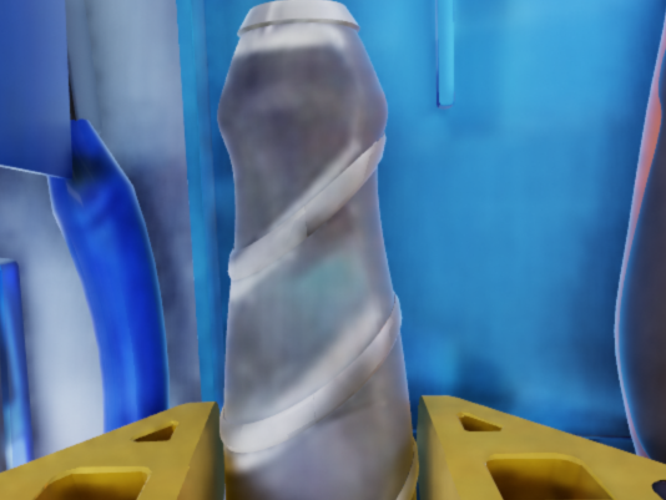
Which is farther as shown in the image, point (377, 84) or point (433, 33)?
point (433, 33)

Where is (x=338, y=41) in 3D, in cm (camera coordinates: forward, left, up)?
(7.0, -0.1, 2.4)

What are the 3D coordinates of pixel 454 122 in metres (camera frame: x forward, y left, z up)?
(0.102, -0.020, 0.021)

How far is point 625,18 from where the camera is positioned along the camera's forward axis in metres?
0.10

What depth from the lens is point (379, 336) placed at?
7.4 cm

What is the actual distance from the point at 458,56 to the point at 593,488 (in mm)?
67

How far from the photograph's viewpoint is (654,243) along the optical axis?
0.262 feet

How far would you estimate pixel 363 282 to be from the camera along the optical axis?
0.07 meters

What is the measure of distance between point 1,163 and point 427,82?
0.212 ft

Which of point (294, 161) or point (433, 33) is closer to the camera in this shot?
point (294, 161)

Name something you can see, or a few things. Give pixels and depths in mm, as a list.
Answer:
- grey striped screwdriver [308, 309]: 71 mm

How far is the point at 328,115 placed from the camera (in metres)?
0.07

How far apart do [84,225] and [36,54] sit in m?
0.03

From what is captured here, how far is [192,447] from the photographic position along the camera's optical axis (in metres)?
0.07

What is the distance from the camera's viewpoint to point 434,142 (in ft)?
0.34

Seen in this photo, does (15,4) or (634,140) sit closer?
(15,4)

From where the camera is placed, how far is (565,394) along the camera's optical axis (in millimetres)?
106

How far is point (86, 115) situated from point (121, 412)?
49 millimetres
